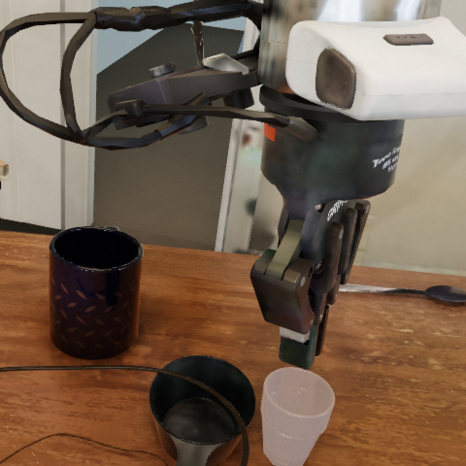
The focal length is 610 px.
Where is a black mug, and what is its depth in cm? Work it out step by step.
Location: (80, 329)
Edges: (96, 226), (96, 360)
Apparent size = 360 - 226 = 134 px
Real size ≈ 12.2 cm
Distance from the camera = focal length * real size / apparent size = 610 * 12.2 / 134 = 55.5 cm
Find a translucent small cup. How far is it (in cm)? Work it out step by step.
Location: (310, 409)
Edges: (262, 416), (329, 416)
Apparent size = 329 - 262 = 67 px
Real size ≈ 4.8 cm
Distance from the camera = focal length * real size / apparent size = 610 * 4.8 / 67 = 43.7 cm
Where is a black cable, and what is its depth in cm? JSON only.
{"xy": [247, 456], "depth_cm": 41.0}
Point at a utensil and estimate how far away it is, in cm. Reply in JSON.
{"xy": [445, 295], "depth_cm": 67.4}
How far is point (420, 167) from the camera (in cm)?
189.0
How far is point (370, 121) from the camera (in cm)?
30.1
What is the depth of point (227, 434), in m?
0.48
